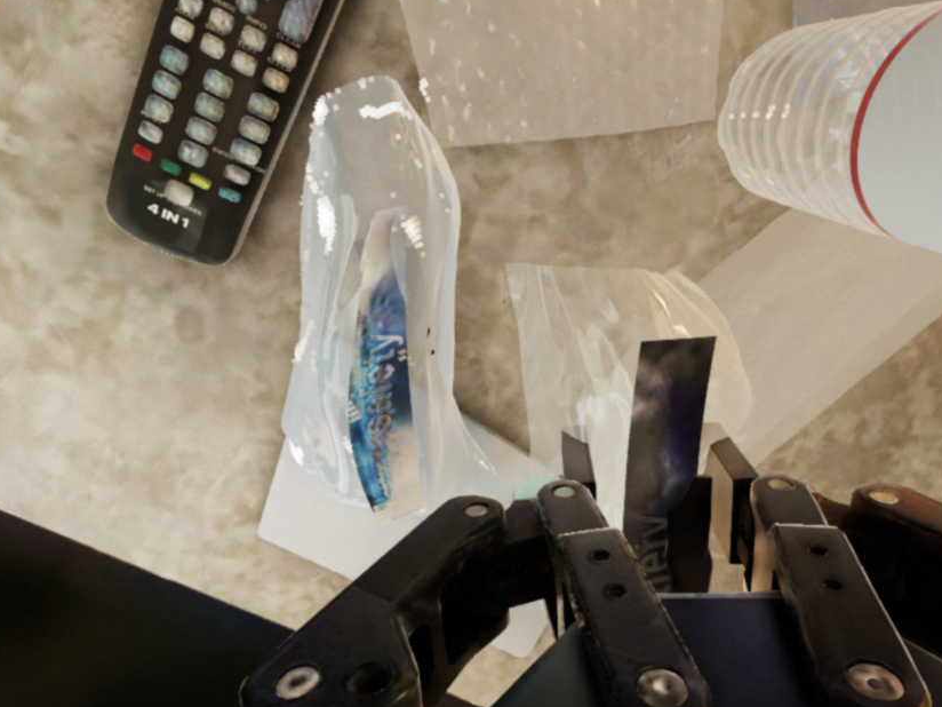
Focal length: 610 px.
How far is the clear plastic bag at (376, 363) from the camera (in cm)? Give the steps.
True span ≈ 14.9 cm
Edges: (339, 88), (398, 518)
Span in pixels = √((398 - 339)² + (518 - 88)²) = 434 px
Depth = focal length · true span / span in pixels = 610 · 14.9 / 434 = 20.9 cm
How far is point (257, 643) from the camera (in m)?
0.188
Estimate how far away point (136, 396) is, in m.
0.264
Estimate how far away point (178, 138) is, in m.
0.202
